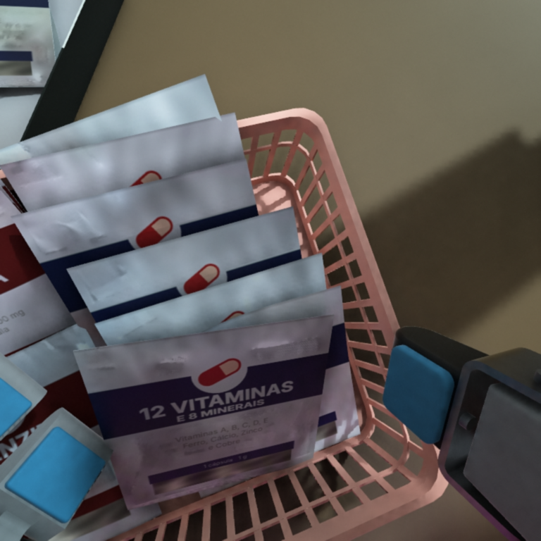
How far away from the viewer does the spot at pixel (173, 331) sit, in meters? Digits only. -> 0.115
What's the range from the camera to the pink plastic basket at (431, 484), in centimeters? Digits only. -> 11.2
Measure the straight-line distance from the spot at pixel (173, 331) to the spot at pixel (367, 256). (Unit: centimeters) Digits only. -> 8.2
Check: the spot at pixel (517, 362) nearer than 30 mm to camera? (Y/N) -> N.
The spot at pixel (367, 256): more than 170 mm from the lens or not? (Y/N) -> N.
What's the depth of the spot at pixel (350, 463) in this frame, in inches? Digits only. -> 6.2
